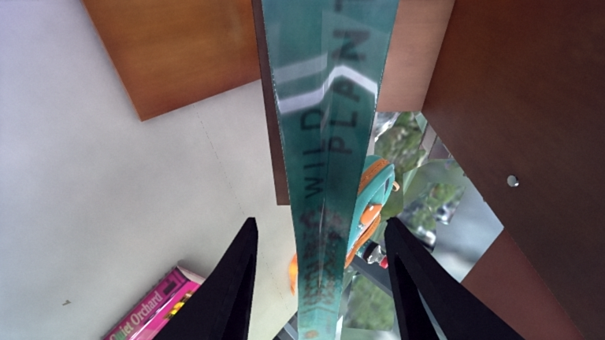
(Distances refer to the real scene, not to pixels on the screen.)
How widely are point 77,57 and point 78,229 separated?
16.1 centimetres

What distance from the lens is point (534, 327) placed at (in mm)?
137

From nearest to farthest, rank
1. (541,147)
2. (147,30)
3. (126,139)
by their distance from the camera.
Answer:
(541,147)
(147,30)
(126,139)

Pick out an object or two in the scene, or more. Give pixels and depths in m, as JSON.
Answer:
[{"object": "teal book", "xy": [337, 66], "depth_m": 0.056}]

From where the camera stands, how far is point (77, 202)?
0.790 feet

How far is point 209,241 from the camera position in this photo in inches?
15.32

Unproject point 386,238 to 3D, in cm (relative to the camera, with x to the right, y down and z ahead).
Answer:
(3.9, 3.2, 11.9)

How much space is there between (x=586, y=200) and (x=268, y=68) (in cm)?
13.7

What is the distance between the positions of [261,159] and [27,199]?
0.25 meters

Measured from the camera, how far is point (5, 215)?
0.681ft

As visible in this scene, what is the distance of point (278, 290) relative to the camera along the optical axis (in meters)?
0.64

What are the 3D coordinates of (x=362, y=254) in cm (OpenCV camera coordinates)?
(16.6, 23.3, 70.7)

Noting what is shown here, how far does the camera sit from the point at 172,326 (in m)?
0.07

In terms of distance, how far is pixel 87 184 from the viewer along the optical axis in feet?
0.79

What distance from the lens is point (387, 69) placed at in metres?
0.22

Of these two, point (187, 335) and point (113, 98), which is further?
point (113, 98)

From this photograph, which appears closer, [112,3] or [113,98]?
[112,3]

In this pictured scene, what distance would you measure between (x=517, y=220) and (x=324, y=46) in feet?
0.48
